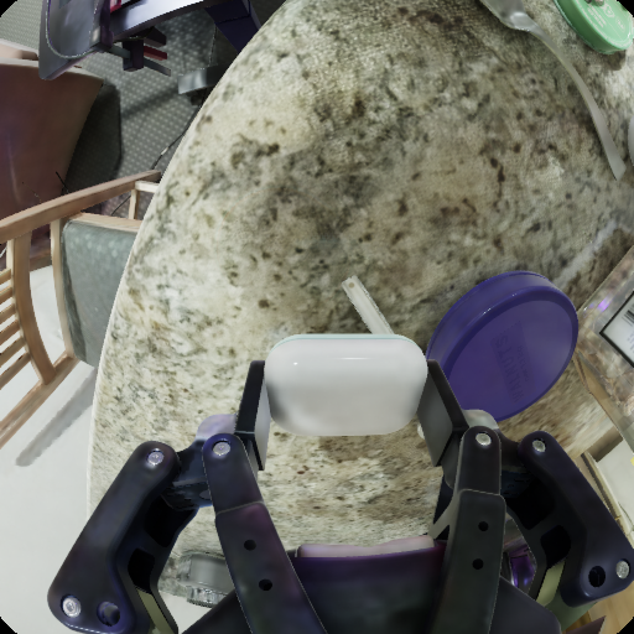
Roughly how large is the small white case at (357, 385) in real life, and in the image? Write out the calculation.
Physical span ≈ 5.5 cm
Endpoints: (266, 385), (424, 385)
Span in pixels = 424 - 266 = 158 px
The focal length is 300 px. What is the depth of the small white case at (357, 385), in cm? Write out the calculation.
Depth = focal length × physical span / span in pixels = 300 × 5.5 / 158 = 10.4 cm
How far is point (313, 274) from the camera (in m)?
0.154
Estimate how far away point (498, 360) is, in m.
0.158
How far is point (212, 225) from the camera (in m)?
0.140
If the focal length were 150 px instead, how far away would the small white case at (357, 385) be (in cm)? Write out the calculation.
Depth = focal length × physical span / span in pixels = 150 × 5.5 / 158 = 5.2 cm
